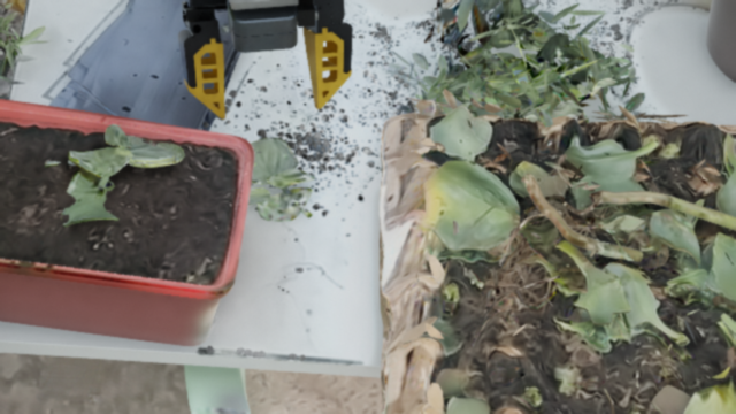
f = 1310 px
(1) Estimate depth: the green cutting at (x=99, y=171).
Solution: approximately 85.0 cm
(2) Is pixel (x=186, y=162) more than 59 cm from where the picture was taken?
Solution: yes
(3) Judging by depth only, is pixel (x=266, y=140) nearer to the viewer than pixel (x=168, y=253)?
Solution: no
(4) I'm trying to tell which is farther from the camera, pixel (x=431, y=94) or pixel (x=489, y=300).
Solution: pixel (x=431, y=94)
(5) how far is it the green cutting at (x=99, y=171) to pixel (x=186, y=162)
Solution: approximately 5.8 cm
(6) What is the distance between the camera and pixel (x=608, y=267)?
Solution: approximately 86.8 cm
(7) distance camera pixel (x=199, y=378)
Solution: approximately 91.3 cm
